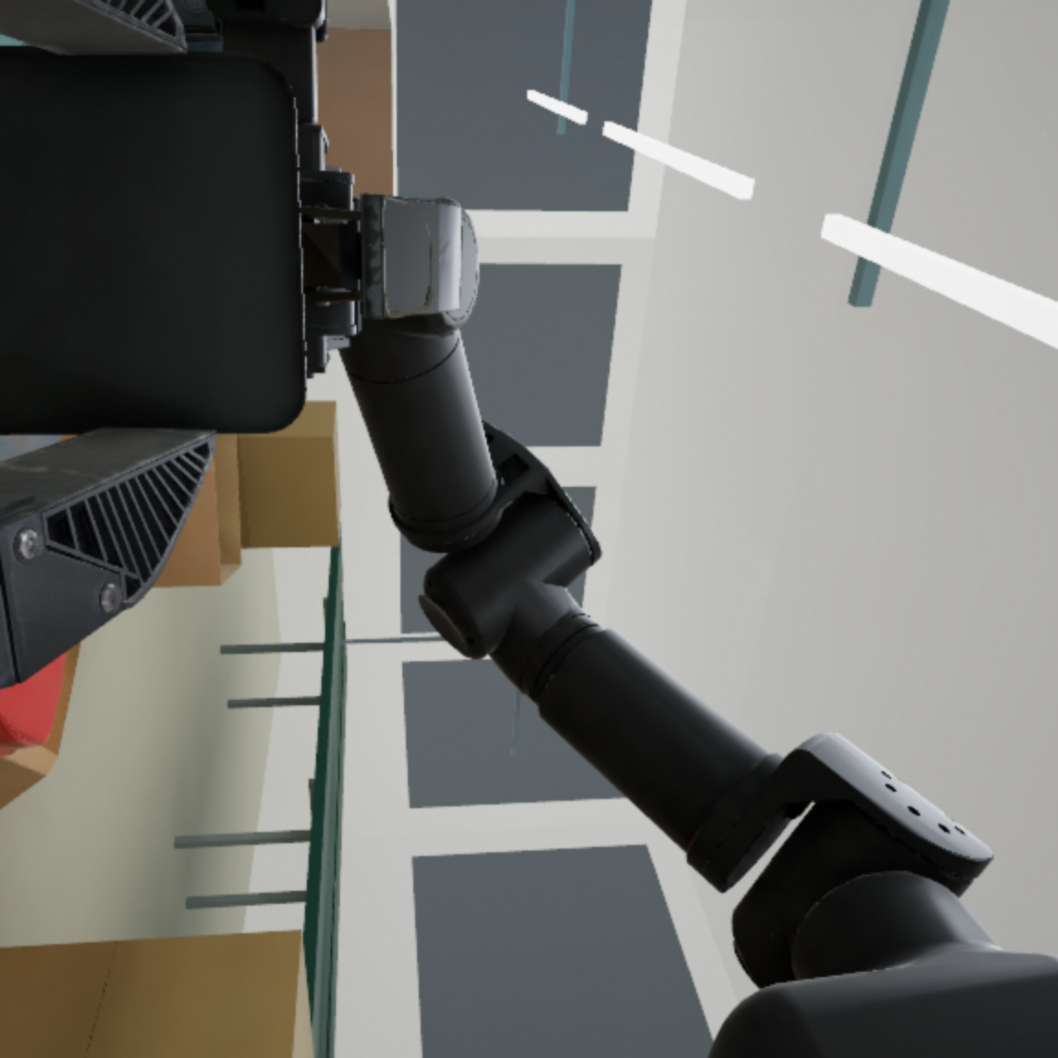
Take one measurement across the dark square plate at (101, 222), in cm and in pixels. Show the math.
Real size ≈ 7.3 cm
Edge pixels: (100, 55), (103, 427)
Apparent size = √((103 - 100)² + (427 - 55)²) = 372 px
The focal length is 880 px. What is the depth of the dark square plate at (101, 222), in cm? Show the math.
Depth = focal length · real size / apparent size = 880 · 7.3 / 372 = 17.3 cm
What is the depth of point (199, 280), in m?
0.184
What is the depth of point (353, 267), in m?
0.276
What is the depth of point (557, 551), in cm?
63.6
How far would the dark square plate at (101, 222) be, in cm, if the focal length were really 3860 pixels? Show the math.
Depth = focal length · real size / apparent size = 3860 · 7.3 / 372 = 75.7 cm
